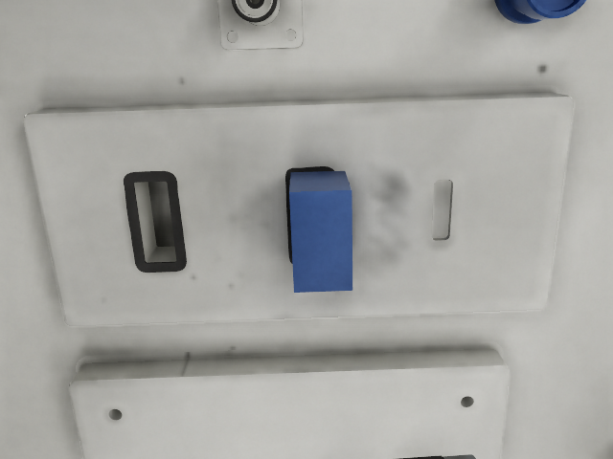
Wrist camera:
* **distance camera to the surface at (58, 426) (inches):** 5.7
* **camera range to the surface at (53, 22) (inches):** 4.4
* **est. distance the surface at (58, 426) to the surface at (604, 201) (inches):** 6.1
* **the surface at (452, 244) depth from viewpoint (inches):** 4.7
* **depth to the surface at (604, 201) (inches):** 5.0
